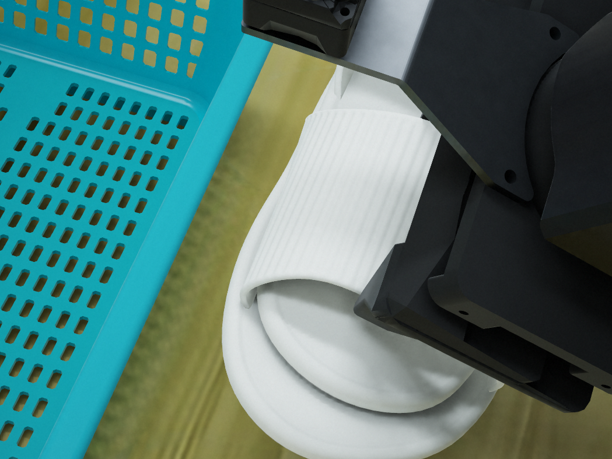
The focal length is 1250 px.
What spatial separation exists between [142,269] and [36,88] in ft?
0.727

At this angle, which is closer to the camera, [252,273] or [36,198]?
[252,273]

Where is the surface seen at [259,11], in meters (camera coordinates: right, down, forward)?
(-0.010, -0.048, 0.275)

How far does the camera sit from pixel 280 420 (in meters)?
0.377

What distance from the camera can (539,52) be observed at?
30.1cm

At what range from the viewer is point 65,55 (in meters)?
0.652

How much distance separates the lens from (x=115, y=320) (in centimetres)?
43.7

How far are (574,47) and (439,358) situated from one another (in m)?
0.147

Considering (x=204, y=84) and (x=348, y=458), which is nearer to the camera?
(x=348, y=458)

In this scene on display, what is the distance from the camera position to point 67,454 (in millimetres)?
403

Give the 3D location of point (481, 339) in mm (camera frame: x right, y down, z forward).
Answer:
(44, 27, 311)

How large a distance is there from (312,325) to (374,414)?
0.111 feet

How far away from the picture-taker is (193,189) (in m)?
0.480

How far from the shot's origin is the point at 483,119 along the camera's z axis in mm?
290

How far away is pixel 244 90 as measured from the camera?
0.517 m

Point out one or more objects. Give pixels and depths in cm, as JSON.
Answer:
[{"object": "blue plastic basket", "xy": [220, 60], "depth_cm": 62.8}]

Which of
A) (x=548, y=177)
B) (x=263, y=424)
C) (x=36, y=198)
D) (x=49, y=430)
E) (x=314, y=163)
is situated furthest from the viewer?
(x=36, y=198)

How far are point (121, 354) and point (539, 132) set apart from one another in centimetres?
19.4
